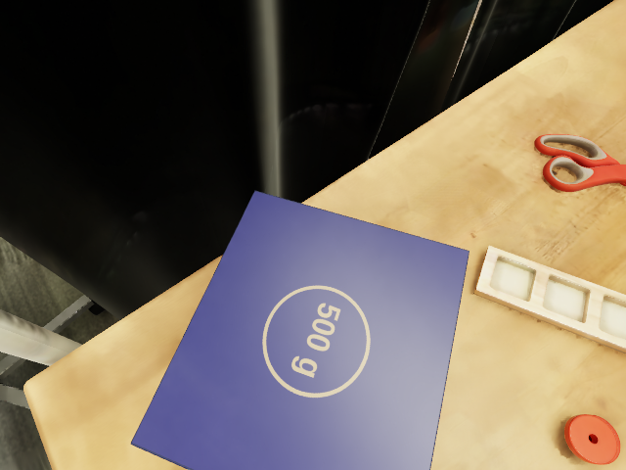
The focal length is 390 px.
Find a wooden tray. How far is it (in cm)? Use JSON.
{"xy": [506, 278], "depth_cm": 39.5}
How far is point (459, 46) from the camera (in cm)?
122.7
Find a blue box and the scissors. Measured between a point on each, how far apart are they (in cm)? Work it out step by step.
Blue box: pixel (364, 382), depth ≈ 24.4 cm
Scissors: pixel (591, 168), depth ≈ 44.2 cm
Offset across the image ≈ 33.1 cm
Depth offset = 44.2 − 24.4 = 19.8 cm
Total distance = √(offset across the image² + depth offset²) = √(33.1² + 19.8²) = 38.6 cm
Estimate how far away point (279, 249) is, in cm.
28.9
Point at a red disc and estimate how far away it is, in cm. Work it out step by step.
Position in the image: (599, 455)
Opposite edges: (575, 455), (606, 424)
Size in pixels = √((606 − 575)² + (455 − 424)²) = 44 px
Physical size ≈ 3.7 cm
Depth = focal length × physical size ÷ size in pixels = 390 × 3.7 ÷ 44 = 32.8 cm
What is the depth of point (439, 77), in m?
1.29
